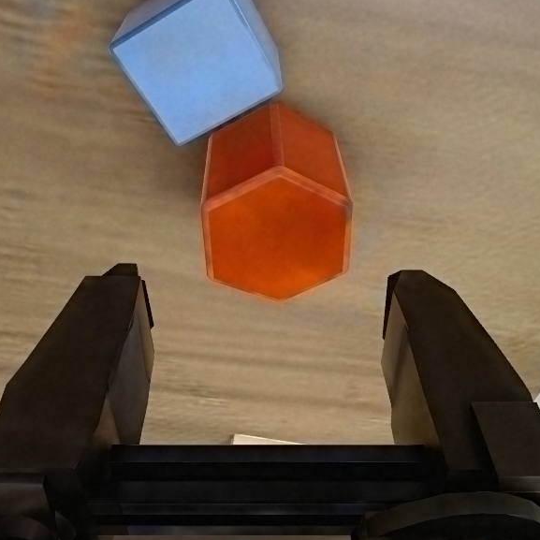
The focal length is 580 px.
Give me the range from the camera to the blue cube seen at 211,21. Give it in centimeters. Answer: 12.3 cm
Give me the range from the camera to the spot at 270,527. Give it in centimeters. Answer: 9.1 cm
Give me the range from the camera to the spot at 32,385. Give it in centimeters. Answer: 9.3 cm
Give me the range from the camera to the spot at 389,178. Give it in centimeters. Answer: 18.1 cm
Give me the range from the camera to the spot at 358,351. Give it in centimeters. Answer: 23.0 cm
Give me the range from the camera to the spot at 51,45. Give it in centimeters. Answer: 15.3 cm
